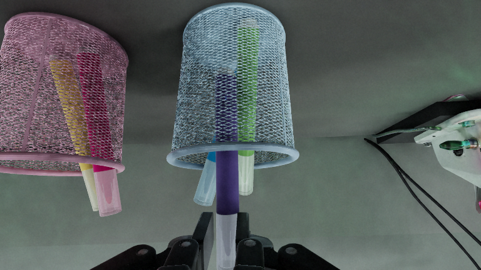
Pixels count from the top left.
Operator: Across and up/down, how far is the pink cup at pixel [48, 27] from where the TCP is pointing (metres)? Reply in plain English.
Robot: Aligning the claw with the pink cup at pixel [48, 27] in the gripper's frame takes 0.118 meters left and 0.132 meters up.
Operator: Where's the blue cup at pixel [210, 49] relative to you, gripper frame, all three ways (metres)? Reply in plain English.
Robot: Measured from the fingertips in the gripper frame, the blue cup at pixel [210, 49] lies 0.018 meters left, 0.129 meters up and 0.053 meters forward.
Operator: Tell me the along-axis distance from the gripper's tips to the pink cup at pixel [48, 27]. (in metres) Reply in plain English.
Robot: Measured along the approach axis, the fingertips are short of the pink cup at pixel [48, 27] by 0.008 meters.
